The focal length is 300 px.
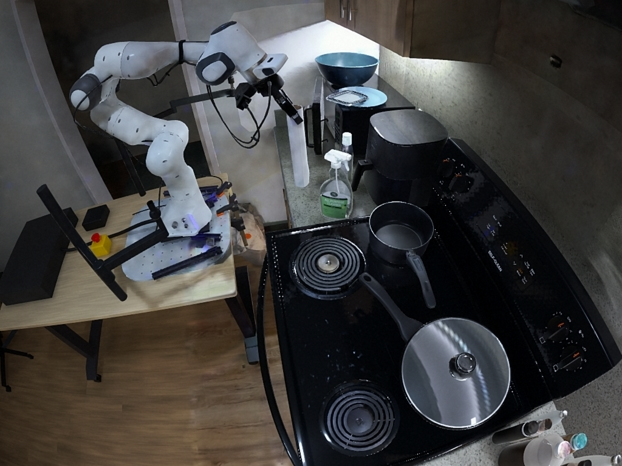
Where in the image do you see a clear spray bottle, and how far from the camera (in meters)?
[340, 185], 0.971 meters

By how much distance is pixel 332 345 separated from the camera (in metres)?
0.720

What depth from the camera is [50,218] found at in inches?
43.96

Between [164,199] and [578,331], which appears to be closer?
[578,331]

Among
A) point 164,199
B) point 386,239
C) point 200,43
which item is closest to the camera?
point 200,43

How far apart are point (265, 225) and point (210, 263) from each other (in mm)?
1153

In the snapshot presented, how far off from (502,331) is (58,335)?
1953mm

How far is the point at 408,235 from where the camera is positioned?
0.931 meters

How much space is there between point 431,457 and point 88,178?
87.42 inches

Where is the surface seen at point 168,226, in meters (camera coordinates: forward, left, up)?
(1.064, 0.540, 0.024)

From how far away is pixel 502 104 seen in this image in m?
0.673

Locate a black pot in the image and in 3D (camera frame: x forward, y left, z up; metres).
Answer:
[392, 230], at (0.951, -0.260, 0.009)

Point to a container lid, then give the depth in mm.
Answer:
(353, 98), 1163 mm

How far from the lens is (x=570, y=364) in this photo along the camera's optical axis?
0.405 metres

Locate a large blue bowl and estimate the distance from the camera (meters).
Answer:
[351,74], 1.163 meters

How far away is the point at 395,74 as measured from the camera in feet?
4.220

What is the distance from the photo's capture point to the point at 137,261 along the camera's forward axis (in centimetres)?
103.2

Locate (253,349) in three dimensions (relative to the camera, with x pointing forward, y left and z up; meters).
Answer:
(1.501, 0.303, -0.617)

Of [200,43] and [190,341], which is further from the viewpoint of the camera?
[190,341]

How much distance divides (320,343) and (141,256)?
77.6 centimetres

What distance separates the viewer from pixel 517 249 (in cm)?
59.4
